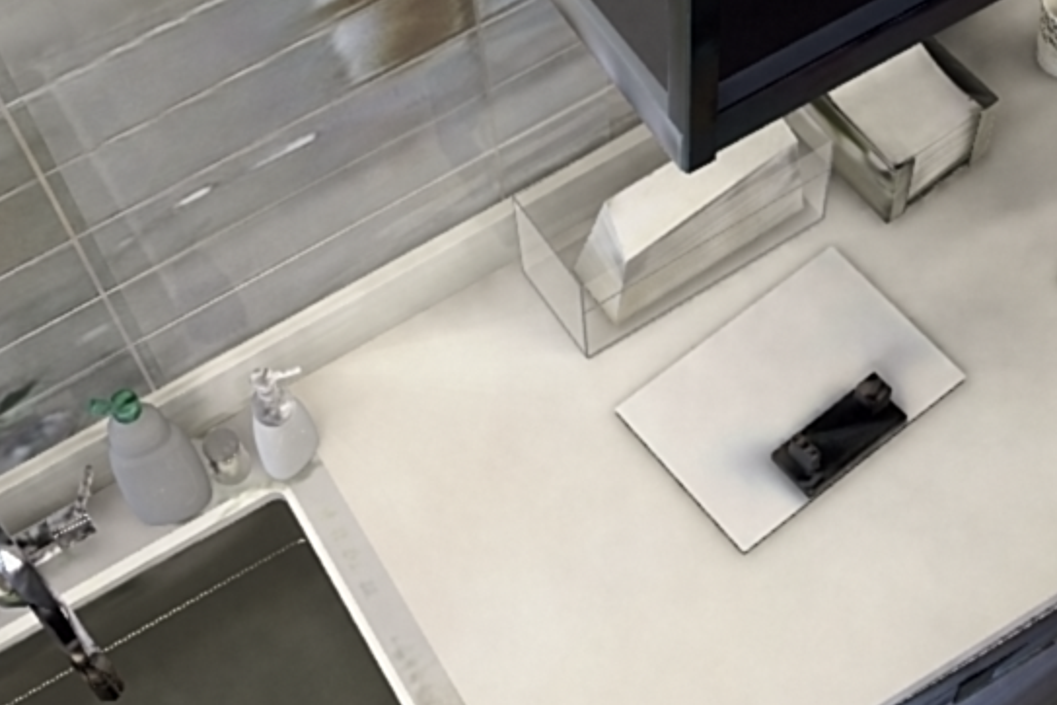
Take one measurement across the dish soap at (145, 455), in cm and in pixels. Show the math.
Physical span ≈ 7.8 cm
Opposite edges: (112, 472), (186, 435)
Apparent span = √((186 − 112)² + (472 − 435)²) = 83 px
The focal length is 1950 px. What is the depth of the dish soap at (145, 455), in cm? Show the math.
Depth = focal length × physical span / apparent span = 1950 × 7.8 / 83 = 183.3 cm
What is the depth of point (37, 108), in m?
1.523
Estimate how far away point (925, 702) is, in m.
1.882
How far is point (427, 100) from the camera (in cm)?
179.8
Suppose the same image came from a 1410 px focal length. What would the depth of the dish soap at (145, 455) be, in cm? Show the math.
Depth = focal length × physical span / apparent span = 1410 × 7.8 / 83 = 132.5 cm
